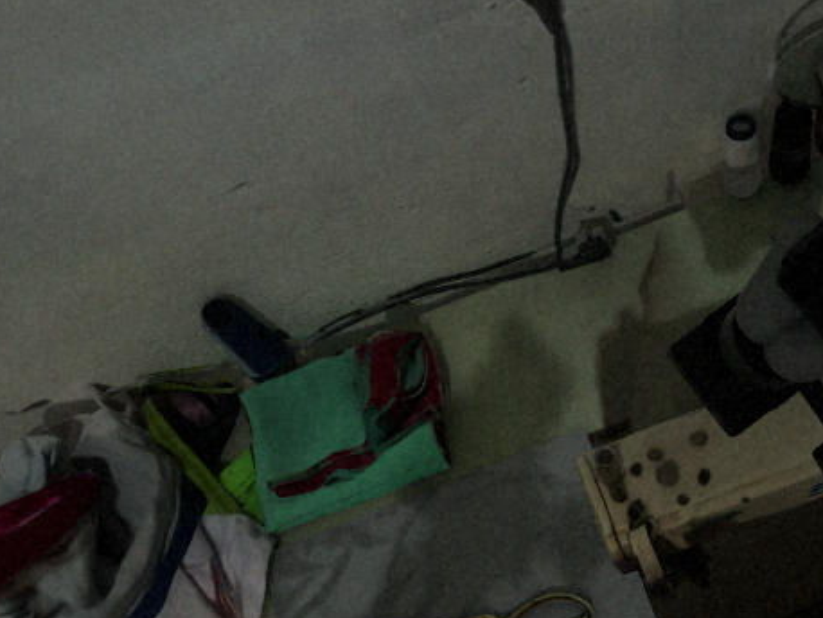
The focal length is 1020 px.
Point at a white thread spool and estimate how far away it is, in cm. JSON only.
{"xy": [734, 162], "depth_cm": 101.1}
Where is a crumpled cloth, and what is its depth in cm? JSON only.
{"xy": [97, 579], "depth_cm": 89.5}
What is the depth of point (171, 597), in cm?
93.9
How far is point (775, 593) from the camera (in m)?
0.87
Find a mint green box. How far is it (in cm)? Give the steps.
Position in the image: (304, 476)
Opposite edges: (313, 361), (364, 501)
Size in pixels = √((364 − 313)² + (501 − 361)²) = 149 px
True size ≈ 14.8 cm
Distance from the camera = focal length × true size / size in pixels = 1020 × 14.8 / 149 = 101.3 cm
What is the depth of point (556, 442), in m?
0.98
